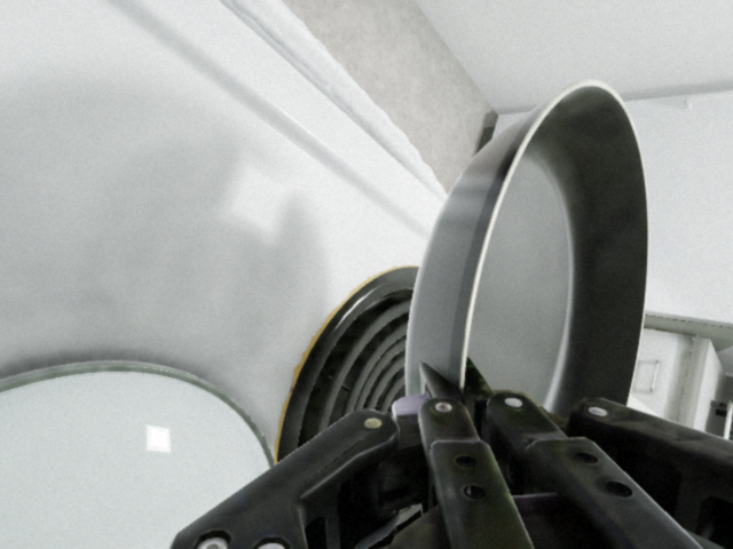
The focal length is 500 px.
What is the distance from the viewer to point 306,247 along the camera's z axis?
0.298 meters

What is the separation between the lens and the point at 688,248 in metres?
1.532

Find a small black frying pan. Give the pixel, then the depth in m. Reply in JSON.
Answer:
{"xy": [549, 217], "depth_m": 0.261}

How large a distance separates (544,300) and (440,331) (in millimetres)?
139

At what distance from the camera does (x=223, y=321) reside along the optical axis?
261 millimetres

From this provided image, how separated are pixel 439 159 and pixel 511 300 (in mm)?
1821

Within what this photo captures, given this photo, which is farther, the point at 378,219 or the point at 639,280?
the point at 378,219

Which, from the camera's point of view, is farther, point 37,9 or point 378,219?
point 378,219

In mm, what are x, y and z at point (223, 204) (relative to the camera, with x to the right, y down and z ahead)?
(-73, -36, 253)

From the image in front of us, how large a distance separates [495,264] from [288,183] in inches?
4.98

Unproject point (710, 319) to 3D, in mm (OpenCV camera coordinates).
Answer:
(958, 126, 1441)

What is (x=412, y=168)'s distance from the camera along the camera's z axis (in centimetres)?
44.8

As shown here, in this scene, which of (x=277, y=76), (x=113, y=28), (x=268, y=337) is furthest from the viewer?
(x=268, y=337)

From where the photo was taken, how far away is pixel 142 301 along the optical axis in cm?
22.7

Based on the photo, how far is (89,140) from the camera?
0.663 ft

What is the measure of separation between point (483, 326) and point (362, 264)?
5.22 inches

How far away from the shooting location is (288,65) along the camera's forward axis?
26.7 centimetres

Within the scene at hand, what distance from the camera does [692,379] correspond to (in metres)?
1.539
